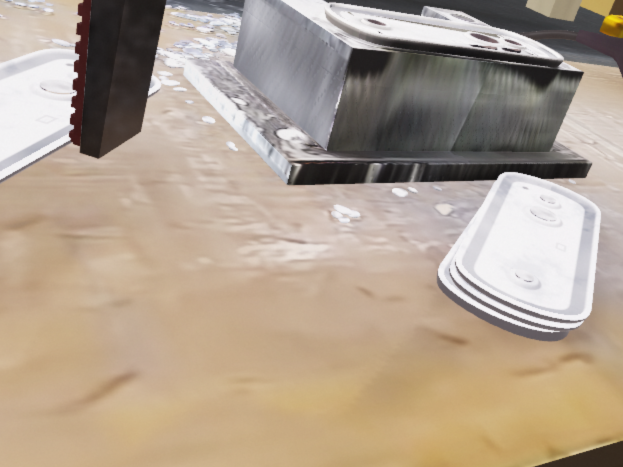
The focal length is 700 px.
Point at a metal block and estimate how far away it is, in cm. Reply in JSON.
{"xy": [451, 66], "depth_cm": 23.8}
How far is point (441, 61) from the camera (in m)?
0.23
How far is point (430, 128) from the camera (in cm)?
24.9
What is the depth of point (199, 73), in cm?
26.7
